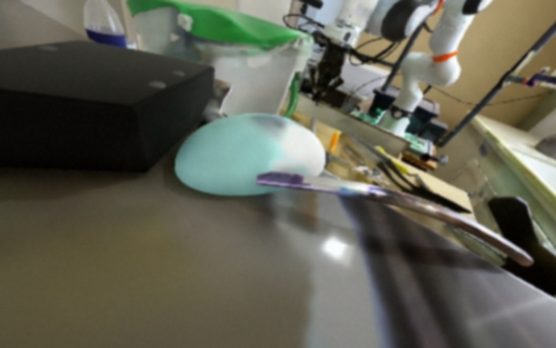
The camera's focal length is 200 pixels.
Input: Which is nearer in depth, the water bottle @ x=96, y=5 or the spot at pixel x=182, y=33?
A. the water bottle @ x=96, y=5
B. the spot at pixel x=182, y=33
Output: B
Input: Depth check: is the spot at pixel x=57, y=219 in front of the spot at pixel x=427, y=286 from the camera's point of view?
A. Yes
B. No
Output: A
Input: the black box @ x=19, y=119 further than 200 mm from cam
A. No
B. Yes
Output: A
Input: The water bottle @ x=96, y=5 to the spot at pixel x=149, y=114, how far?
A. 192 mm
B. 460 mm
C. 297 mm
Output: B
